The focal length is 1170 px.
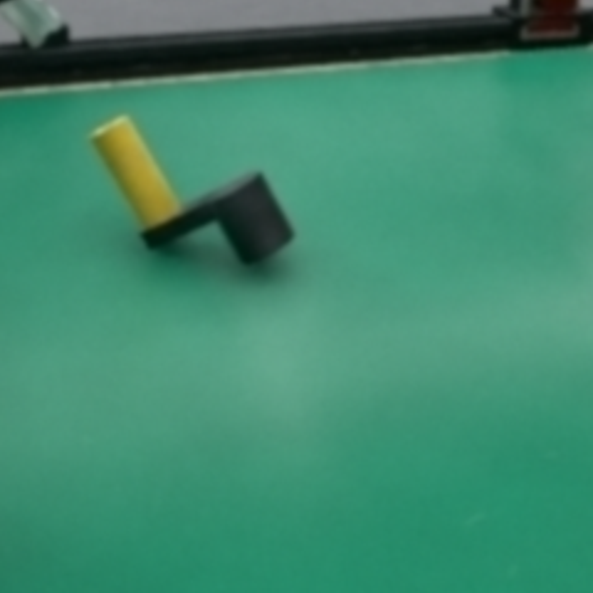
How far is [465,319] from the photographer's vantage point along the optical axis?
40.0cm

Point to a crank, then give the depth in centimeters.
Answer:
(245,218), 41.0 centimeters

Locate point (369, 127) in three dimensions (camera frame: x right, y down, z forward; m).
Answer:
(0.036, -0.083, 0.564)

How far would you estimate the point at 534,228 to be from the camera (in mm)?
469

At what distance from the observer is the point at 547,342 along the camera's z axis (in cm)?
38.9

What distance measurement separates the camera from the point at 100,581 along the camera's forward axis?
28.1cm

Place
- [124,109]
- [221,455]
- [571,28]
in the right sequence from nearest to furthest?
[221,455] → [124,109] → [571,28]

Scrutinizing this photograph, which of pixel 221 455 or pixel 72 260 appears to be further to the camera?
pixel 72 260

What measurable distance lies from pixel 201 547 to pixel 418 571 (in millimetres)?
54

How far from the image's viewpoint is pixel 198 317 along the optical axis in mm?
393

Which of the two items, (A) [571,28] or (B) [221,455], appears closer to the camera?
(B) [221,455]

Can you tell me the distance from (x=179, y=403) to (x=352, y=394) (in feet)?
0.171

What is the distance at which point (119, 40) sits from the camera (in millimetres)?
621

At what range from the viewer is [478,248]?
450mm

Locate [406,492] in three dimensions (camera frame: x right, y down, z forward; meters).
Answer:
(0.030, 0.052, 0.315)

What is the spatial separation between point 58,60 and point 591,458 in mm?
378

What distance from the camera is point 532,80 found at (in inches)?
25.38

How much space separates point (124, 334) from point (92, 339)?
1.0 cm
